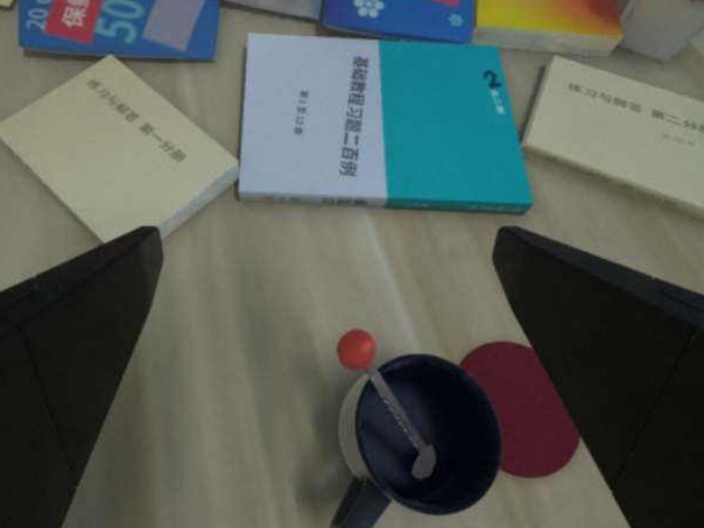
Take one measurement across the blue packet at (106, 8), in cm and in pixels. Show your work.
Real span ≈ 22.0 cm
Endpoints: (18, 8), (220, 8)
Apparent span = 220 − 18 = 202 px
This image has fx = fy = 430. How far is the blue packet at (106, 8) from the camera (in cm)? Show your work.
Distance from the camera = focal length × real span / apparent span = 430 × 22.0 / 202 = 46.8 cm
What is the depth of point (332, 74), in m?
0.44
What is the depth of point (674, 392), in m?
0.07
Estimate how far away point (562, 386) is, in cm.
8.9
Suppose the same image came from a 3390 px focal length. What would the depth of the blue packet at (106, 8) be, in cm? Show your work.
Distance from the camera = focal length × real span / apparent span = 3390 × 22.0 / 202 = 369.2 cm
